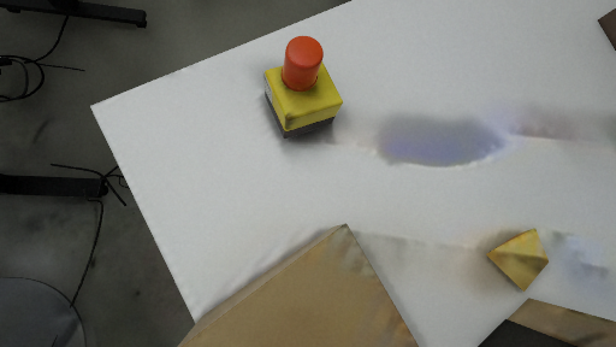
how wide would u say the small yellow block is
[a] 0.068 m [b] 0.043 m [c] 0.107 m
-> [a] 0.068 m
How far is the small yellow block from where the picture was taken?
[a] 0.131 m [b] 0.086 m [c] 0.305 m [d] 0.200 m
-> [c] 0.305 m
